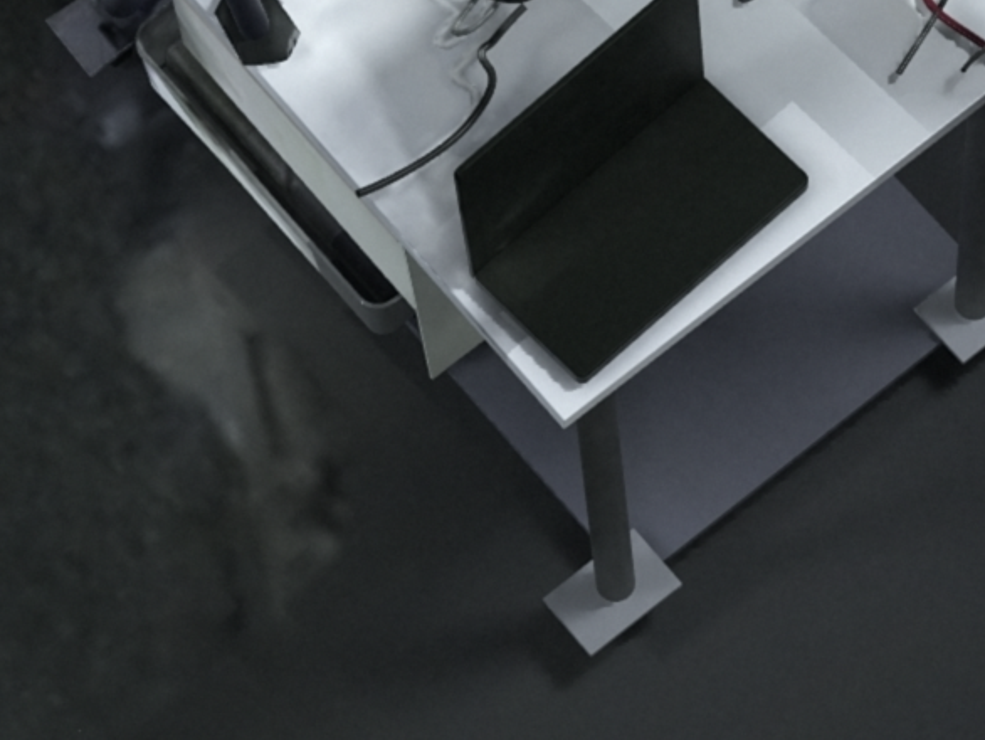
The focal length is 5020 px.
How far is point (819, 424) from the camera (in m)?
4.996
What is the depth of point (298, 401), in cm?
511.8
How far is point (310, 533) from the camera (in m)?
5.059
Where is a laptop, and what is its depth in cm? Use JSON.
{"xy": [636, 162], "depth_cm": 436.1}
